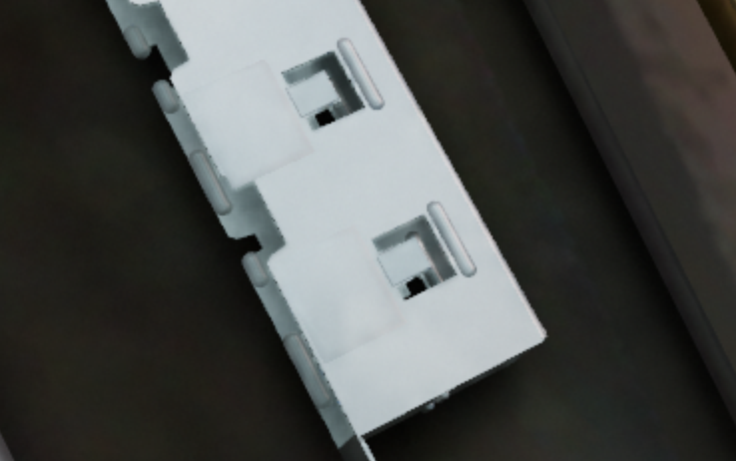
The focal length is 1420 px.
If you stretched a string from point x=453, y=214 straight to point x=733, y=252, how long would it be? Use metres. around 0.038 m
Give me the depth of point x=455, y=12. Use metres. around 0.204 m
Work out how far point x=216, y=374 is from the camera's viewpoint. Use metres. around 0.187 m
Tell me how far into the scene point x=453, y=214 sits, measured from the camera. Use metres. around 0.180 m
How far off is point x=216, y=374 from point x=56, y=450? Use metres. around 0.023 m
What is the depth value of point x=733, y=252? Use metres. around 0.187 m
